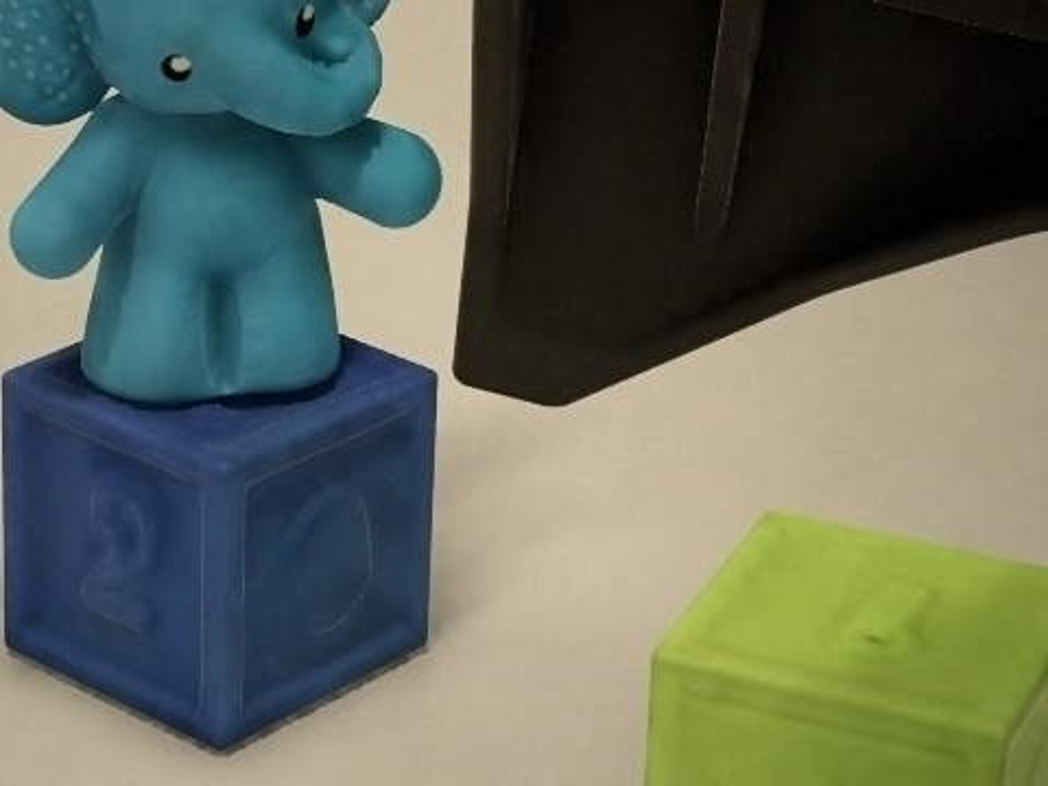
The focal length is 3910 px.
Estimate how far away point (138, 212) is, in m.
0.640
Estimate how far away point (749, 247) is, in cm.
38.5
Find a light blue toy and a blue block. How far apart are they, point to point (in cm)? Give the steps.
Light blue toy: at (271, 112), depth ≈ 62.8 cm
Blue block: at (221, 501), depth ≈ 62.9 cm
Gap in the image plane ≈ 6.3 cm
Depth gap = 62.9 − 62.8 = 0.1 cm
Straight-line distance = √(gap in the image plane² + depth gap²) = √(6.3² + 0.1²) = 6.3 cm
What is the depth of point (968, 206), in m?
0.367
